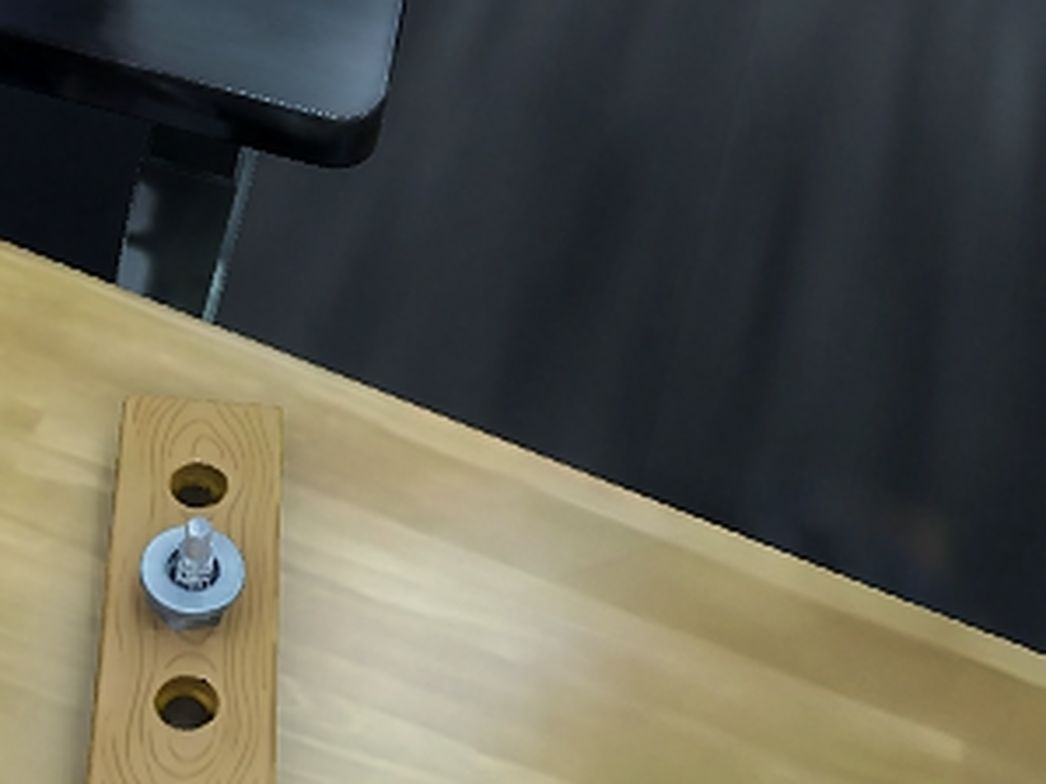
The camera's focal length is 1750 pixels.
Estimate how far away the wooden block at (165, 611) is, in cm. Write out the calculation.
True size ≈ 4.1 cm
Endpoints: (102, 608), (279, 617)
Size in the image = √((279 - 102)² + (617 - 608)²) = 177 px
Depth = focal length × true size / size in the image = 1750 × 4.1 / 177 = 40.5 cm
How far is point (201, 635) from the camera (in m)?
0.40
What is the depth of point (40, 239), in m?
1.14
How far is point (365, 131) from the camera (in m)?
0.54
